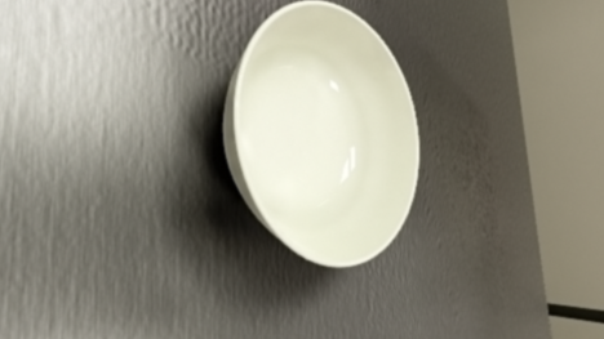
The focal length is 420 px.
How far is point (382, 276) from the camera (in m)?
0.301
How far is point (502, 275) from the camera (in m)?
0.444
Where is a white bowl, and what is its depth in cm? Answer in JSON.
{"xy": [346, 181], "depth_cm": 26.6}
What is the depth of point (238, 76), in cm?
17.4
